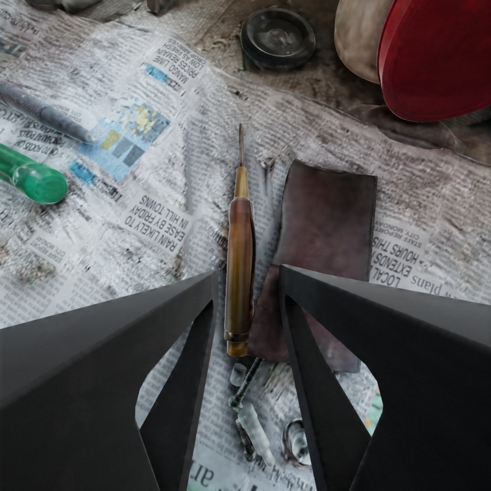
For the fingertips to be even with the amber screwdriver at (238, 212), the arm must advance 17 millimeters.
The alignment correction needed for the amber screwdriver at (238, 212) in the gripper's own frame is 5 millimeters to the left and 28 millimeters up.
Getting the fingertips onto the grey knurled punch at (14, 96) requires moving 136 millimeters to the left, 88 millimeters up and 58 millimeters forward.
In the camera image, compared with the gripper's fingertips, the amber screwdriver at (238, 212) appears higher.
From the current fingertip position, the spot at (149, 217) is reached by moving 56 millimeters to the left, 23 millimeters up and 30 millimeters forward.
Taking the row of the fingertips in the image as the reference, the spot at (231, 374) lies below it.
